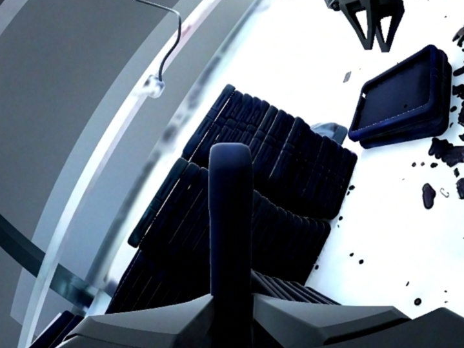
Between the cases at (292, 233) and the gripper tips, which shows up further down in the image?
The gripper tips
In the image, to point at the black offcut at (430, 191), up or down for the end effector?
up
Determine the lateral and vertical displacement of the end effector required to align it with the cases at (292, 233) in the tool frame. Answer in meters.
0.107 right, then 0.032 down
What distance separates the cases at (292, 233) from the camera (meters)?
0.375
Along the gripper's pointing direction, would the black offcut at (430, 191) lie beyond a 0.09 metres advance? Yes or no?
Yes
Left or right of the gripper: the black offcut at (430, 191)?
right
